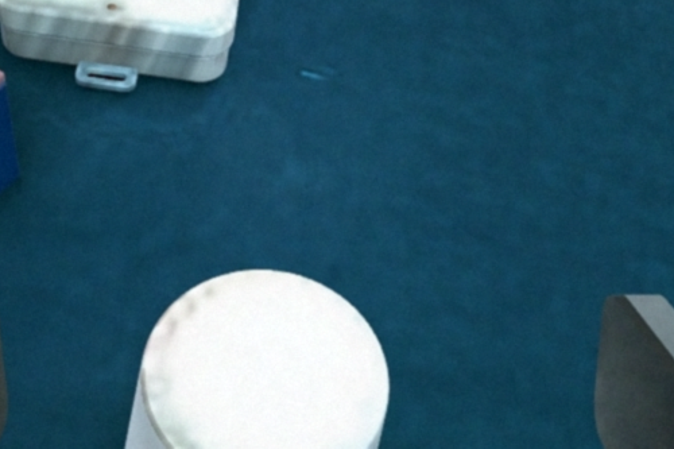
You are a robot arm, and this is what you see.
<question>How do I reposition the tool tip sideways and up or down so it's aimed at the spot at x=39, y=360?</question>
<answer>left by 3.4 inches, down by 2.7 inches</answer>
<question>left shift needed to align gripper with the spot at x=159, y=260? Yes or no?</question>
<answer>yes</answer>
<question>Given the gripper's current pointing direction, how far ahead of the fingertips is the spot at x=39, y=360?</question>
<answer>5.0 inches</answer>
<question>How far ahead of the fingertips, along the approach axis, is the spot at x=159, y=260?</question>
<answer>6.5 inches</answer>
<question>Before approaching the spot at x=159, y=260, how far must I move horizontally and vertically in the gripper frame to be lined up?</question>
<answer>left by 2.2 inches, down by 1.9 inches</answer>
